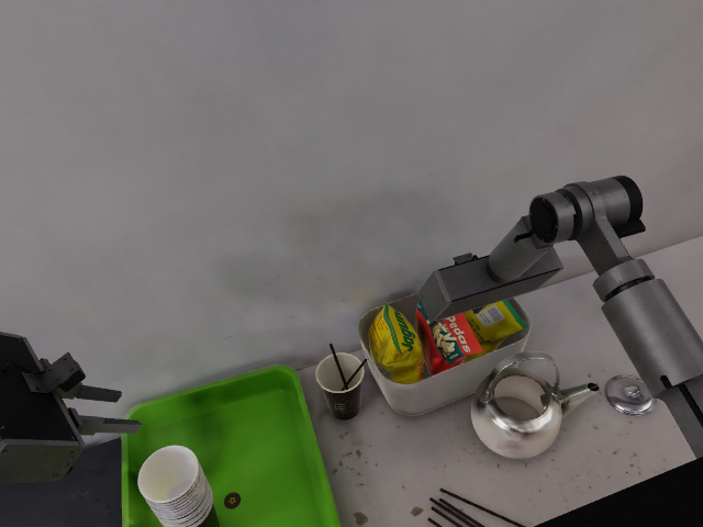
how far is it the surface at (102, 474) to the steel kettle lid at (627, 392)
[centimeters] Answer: 81.2
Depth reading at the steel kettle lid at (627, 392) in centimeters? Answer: 91.9
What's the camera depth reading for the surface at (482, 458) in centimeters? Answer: 87.8
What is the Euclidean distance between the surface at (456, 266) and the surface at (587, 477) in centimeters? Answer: 38.4
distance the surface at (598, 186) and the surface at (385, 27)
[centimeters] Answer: 29.5
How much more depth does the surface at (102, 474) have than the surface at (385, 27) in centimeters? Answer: 22.1
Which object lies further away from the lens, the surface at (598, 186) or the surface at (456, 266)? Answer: surface at (456, 266)
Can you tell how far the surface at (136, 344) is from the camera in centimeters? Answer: 86.6
